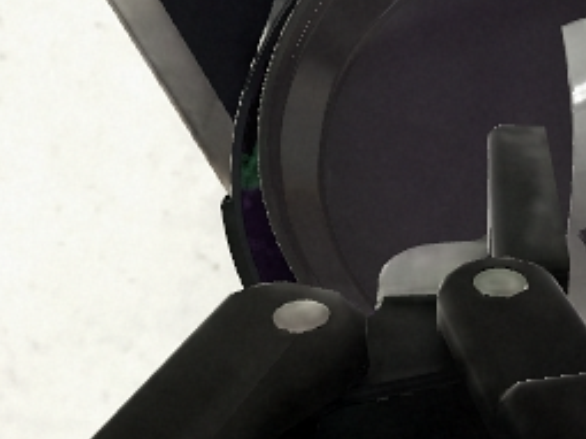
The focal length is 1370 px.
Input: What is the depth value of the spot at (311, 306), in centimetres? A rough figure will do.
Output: 12 centimetres
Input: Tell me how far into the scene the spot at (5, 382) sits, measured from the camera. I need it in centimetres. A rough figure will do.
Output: 36 centimetres
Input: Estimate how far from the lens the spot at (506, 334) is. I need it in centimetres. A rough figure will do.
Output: 12 centimetres
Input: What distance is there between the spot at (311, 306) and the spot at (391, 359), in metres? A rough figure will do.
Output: 0.01 metres
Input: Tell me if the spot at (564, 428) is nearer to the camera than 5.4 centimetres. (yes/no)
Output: no
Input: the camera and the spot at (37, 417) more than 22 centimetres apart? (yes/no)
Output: yes
